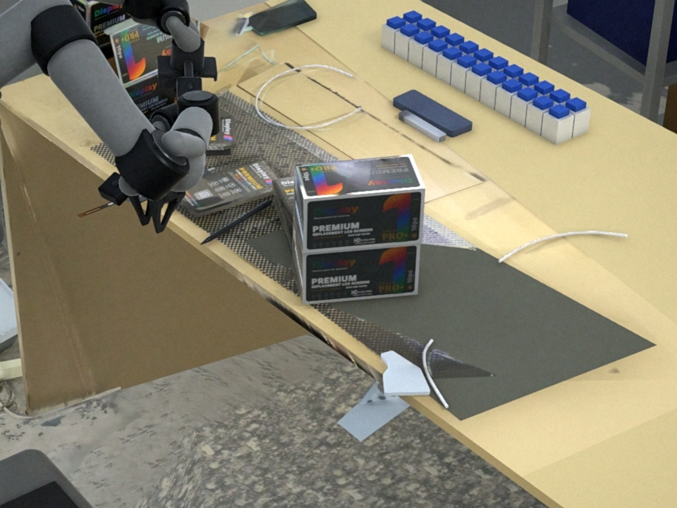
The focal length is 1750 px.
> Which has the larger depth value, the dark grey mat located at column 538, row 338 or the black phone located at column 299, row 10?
the black phone
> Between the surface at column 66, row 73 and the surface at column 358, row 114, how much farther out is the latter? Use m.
roughly 0.88 m
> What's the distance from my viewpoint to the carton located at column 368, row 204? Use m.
roughly 2.69 m
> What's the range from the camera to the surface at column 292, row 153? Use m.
roughly 3.15 m
